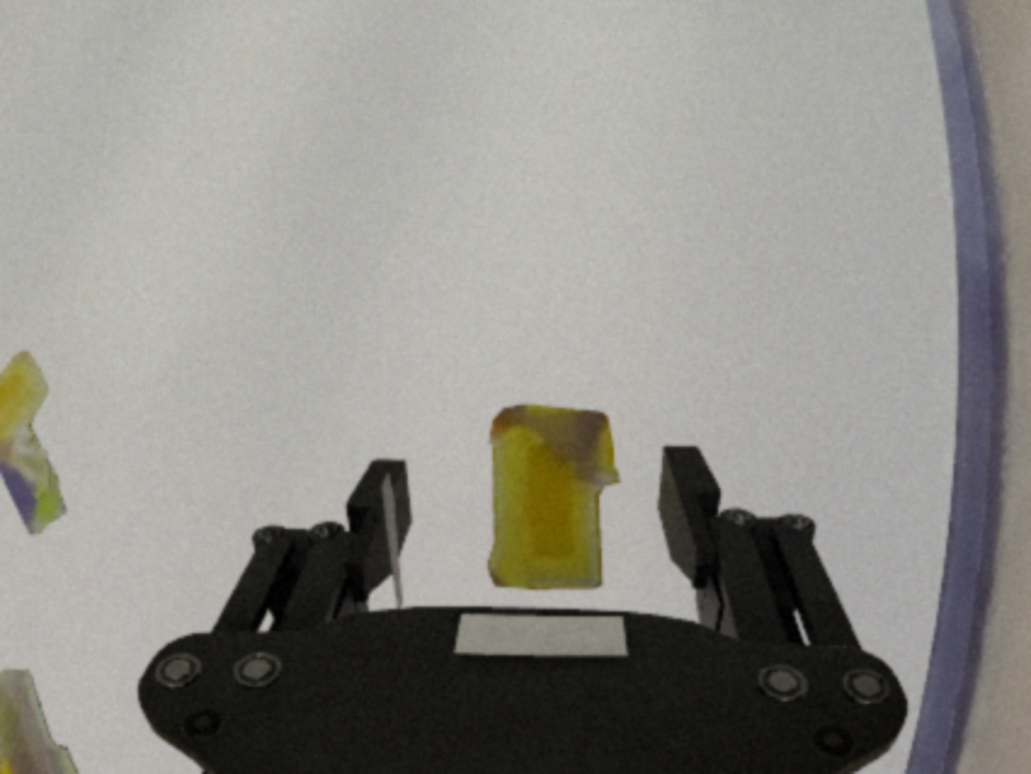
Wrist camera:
What's the grasp width for the yellow rectangular slab at column 551, row 508?
=> About 24 mm.
Guess the length of the yellow rectangular slab at column 551, row 508.
=> About 42 mm.
Estimate how far from the lens the yellow rectangular slab at column 551, row 508 is.
=> About 151 mm.
